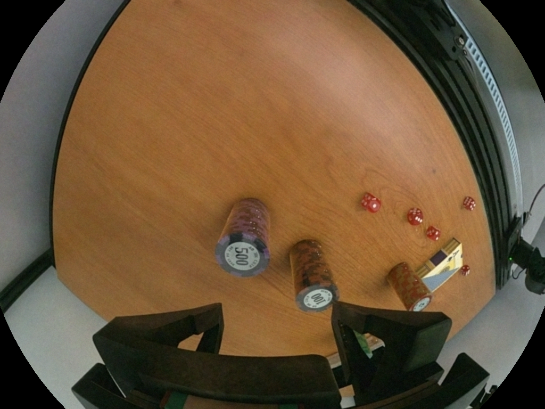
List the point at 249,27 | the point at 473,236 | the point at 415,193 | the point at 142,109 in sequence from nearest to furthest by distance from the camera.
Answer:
the point at 249,27
the point at 142,109
the point at 415,193
the point at 473,236

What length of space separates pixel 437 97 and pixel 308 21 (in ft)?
0.579

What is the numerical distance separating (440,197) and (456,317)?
0.471m

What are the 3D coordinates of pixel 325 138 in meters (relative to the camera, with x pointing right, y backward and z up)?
(0.049, -0.174, 0.061)

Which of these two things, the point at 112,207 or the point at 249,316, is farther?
the point at 249,316

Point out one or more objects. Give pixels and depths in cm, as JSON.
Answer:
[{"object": "red die", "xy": [369, 202], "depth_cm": 18.1}]

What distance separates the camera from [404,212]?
204mm

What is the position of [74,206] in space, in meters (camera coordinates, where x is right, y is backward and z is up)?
(-0.294, -0.195, -0.004)

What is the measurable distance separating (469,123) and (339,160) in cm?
21.2

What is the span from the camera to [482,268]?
10.29 inches

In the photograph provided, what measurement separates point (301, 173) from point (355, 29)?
6.39 inches

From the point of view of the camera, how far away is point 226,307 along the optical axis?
0.256 meters

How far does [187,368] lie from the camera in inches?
1.28

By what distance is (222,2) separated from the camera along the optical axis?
0.119 metres

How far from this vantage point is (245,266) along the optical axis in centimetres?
14.2

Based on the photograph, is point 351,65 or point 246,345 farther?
point 246,345

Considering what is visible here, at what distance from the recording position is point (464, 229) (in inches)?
8.57

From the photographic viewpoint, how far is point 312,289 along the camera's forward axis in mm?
152
